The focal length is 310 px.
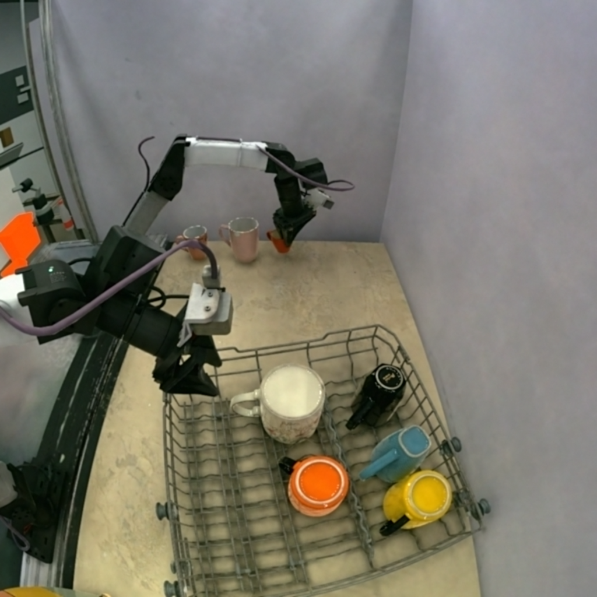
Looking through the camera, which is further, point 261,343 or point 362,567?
point 261,343

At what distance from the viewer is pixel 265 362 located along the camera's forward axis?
0.645 m

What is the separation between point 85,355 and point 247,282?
1.539 ft

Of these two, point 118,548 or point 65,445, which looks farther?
point 65,445

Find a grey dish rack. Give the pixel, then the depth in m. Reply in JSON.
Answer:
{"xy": [457, 500], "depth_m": 0.385}

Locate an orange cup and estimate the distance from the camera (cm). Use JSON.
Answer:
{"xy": [309, 485], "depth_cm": 38.4}

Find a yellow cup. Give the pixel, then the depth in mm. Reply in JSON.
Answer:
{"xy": [428, 491], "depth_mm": 368}

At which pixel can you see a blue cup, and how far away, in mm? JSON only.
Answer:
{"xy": [403, 451], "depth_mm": 400}

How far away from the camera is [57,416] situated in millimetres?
493

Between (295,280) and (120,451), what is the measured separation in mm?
599

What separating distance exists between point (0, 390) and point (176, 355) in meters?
0.683

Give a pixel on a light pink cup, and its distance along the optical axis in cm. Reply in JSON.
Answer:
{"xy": [242, 230], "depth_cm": 88.0}

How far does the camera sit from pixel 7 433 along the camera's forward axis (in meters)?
0.437

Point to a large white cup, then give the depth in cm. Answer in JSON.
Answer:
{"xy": [289, 411], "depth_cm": 43.9}

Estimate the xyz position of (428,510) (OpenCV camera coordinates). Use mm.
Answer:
(187, 306, 346)

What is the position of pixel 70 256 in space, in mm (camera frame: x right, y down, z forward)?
(-834, -152, 909)

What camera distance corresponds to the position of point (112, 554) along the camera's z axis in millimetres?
327

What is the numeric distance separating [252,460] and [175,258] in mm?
649

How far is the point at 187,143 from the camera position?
21.45 inches

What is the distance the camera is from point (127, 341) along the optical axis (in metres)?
0.323

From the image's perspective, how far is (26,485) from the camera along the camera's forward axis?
292 mm

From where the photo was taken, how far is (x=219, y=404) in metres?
0.566
